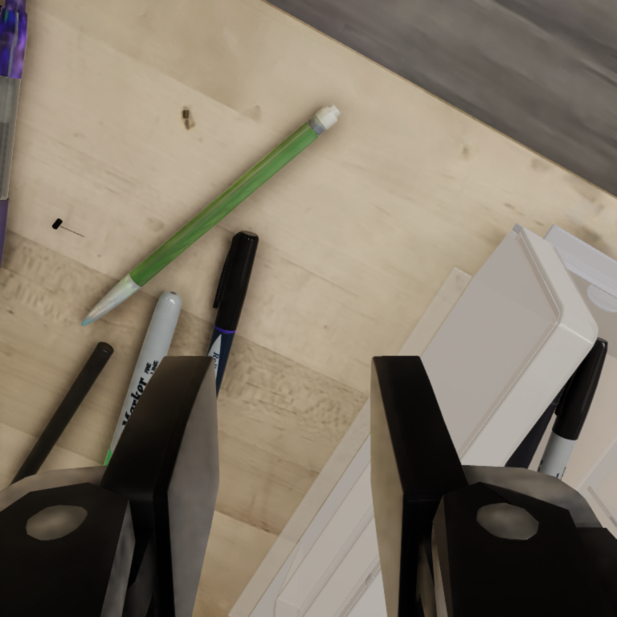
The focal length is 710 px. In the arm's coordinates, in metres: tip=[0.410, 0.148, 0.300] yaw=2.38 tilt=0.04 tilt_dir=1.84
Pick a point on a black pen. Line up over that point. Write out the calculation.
Black pen: at (40, 447)
Spot straight below the gripper: (286, 180)
Offset right in the picture ≈ -0.119 m
Offset up in the picture ≈ -0.126 m
Picture right, in the arm's axes = (cos(yaw), sin(yaw)) = (cos(2.38), sin(2.38)) = (-0.724, 0.690)
Picture up, in the arm's axes = (-sin(yaw), cos(yaw)) = (-0.690, -0.724)
Move = offset right · picture right + offset up · picture up = -0.119 · (-0.724, 0.690) + (-0.126) · (-0.690, -0.724) = (0.173, 0.009) m
Goal = tip + move = (0.410, 0.148) + (0.173, 0.009) = (0.583, 0.157) m
Length of the move = √(0.173² + 0.009²) = 0.173 m
Lined up before the move (within 0.02 m)? 0.173 ≥ 0.02, so no
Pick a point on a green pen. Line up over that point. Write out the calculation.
Green pen: at (169, 252)
Spot straight below the gripper: (286, 180)
Offset right in the picture ≈ -0.052 m
Offset up in the picture ≈ -0.030 m
Picture right, in the arm's axes = (cos(yaw), sin(yaw)) = (cos(2.38), sin(2.38)) = (-0.724, 0.690)
Picture up, in the arm's axes = (-sin(yaw), cos(yaw)) = (-0.690, -0.724)
Move = offset right · picture right + offset up · picture up = -0.052 · (-0.724, 0.690) + (-0.030) · (-0.690, -0.724) = (0.058, -0.014) m
Goal = tip + move = (0.410, 0.148) + (0.058, -0.014) = (0.468, 0.134) m
Length of the move = √(0.058² + (-0.014)²) = 0.060 m
Lined up before the move (within 0.02 m)? 0.060 ≥ 0.02, so no
